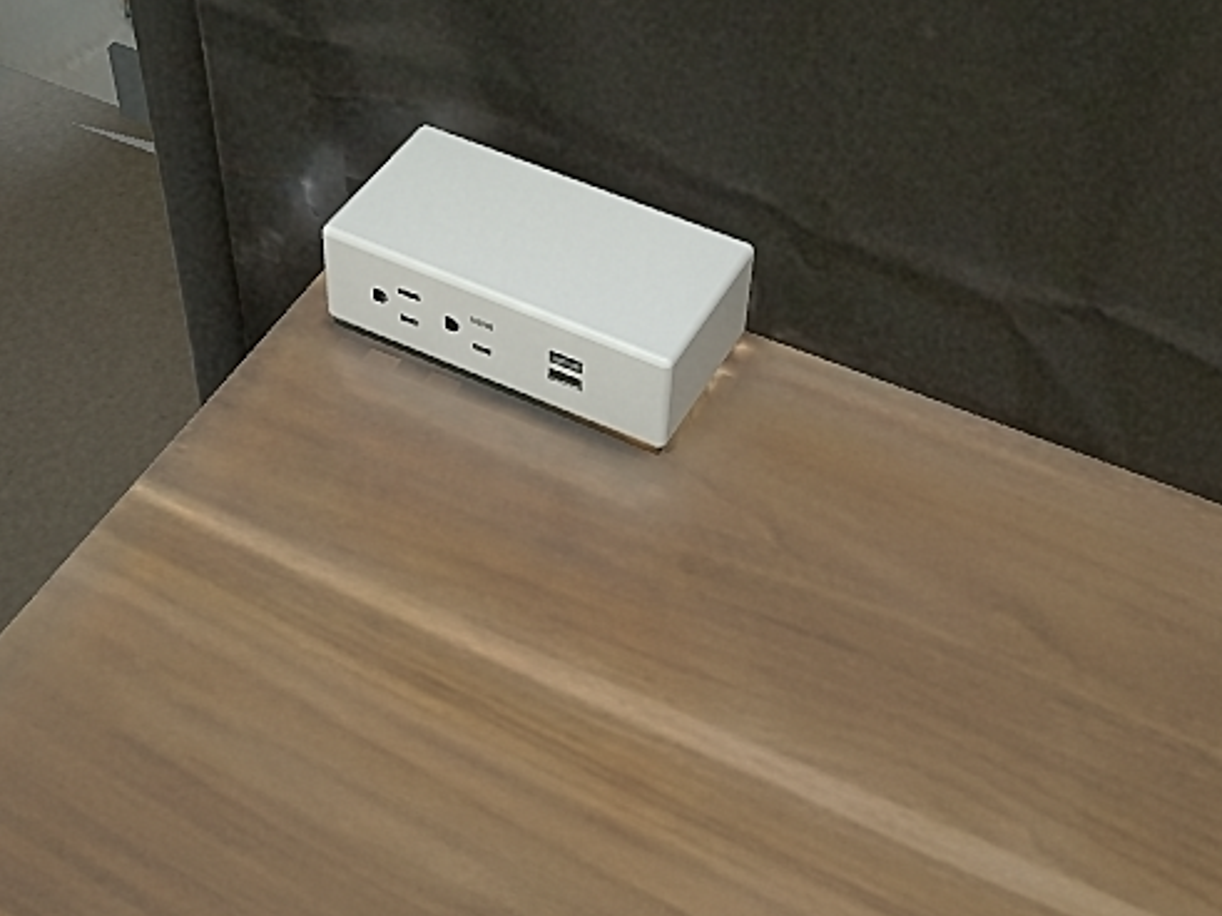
Q: Width of the white power socket box please. Roughly is fine.
A: 8 centimetres
Q: Sanity check: how long is the white power socket box really? Roughly is fine.
A: 15 centimetres
Q: What depth would a depth sensor at the camera report for the white power socket box? Roughly is fine.
A: 72 centimetres
